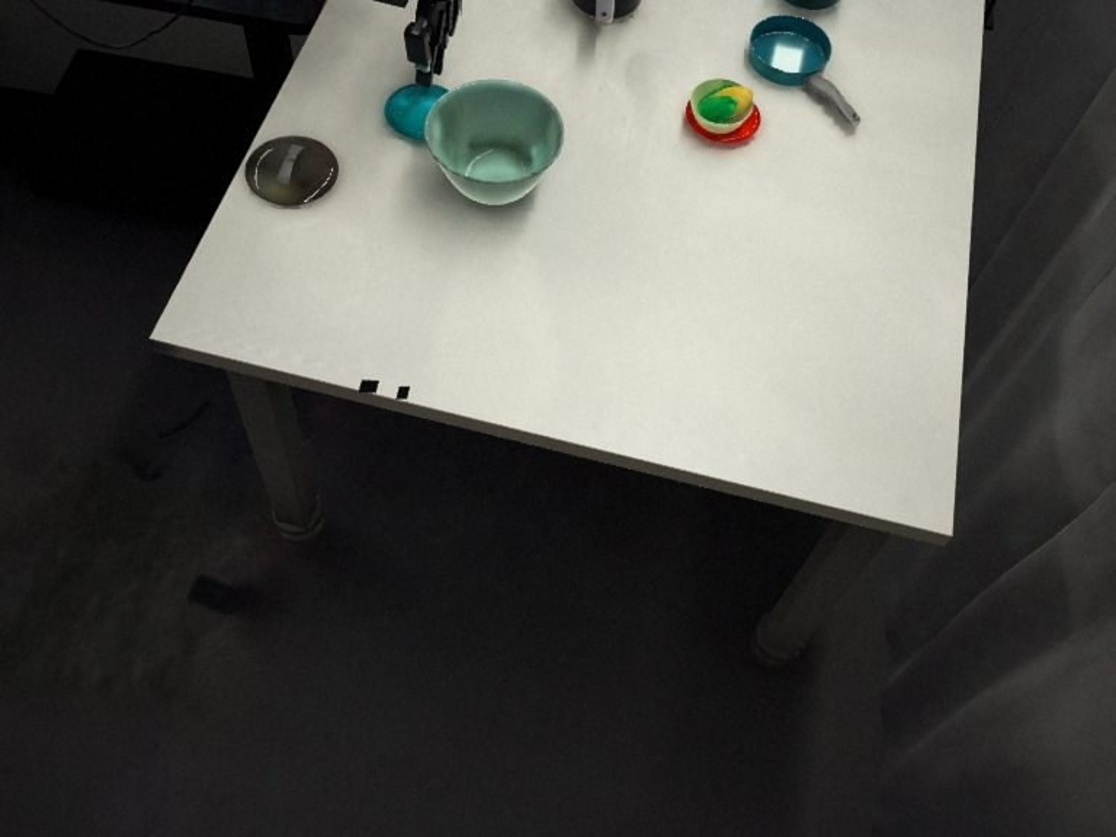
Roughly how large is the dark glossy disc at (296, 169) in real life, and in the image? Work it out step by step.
True span ≈ 11.3 cm
Endpoints: (245, 175), (338, 165)
Apparent span = √((338 − 245)² + (175 − 165)²) = 94 px
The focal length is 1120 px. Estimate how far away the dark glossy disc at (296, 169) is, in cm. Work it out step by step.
Depth = focal length × true span / apparent span = 1120 × 11.3 / 94 = 134.6 cm
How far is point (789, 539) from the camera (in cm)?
204.9
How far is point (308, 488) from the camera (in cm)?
182.8
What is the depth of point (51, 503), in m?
1.978
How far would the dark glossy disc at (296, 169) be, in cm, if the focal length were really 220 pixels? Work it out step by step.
Depth = focal length × true span / apparent span = 220 × 11.3 / 94 = 26.4 cm
